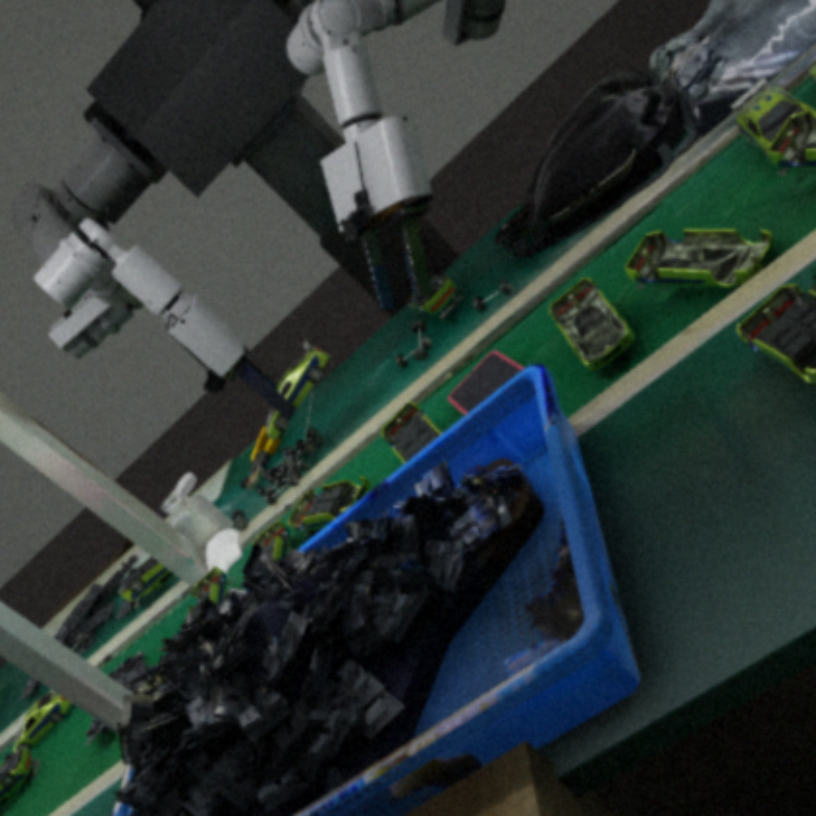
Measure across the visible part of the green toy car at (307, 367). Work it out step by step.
Physical size ≈ 8.0 cm
Edges: (287, 399), (320, 349)
Size in the image = sqrt((320 - 287)^2 + (399 - 349)^2) = 60 px
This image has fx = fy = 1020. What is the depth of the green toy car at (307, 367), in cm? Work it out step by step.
Distance = focal length * physical size / size in the image = 1020 * 8.0 / 60 = 136.0 cm
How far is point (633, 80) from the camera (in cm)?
136.0
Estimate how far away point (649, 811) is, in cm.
161.2
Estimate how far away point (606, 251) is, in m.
1.189
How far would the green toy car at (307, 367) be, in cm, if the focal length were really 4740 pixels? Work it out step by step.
Distance = focal length * physical size / size in the image = 4740 * 8.0 / 60 = 632.0 cm
